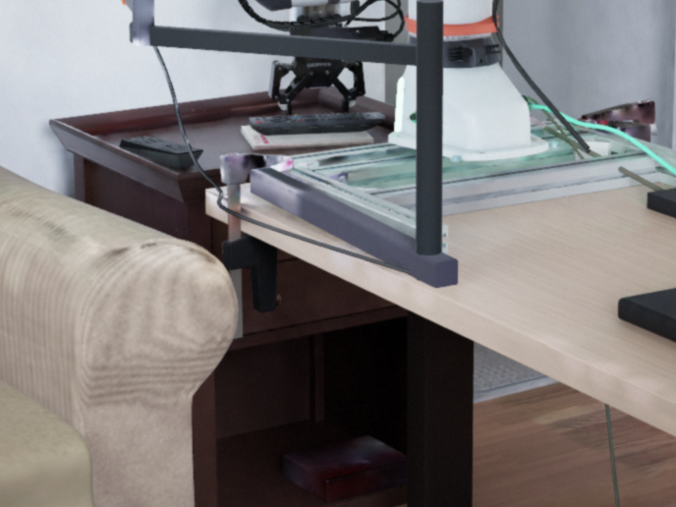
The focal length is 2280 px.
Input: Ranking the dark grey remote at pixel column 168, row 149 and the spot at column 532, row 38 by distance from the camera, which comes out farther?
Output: spot at column 532, row 38
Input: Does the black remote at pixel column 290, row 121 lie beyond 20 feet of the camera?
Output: no
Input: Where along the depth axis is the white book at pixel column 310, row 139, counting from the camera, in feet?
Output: 11.5
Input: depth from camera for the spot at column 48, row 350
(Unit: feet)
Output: 9.1
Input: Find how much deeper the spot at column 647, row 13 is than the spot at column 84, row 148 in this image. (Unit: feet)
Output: 4.3
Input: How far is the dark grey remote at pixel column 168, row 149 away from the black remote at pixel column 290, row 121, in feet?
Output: 0.8
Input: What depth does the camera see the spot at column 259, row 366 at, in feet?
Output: 12.5
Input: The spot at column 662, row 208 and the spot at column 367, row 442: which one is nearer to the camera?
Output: spot at column 662, row 208
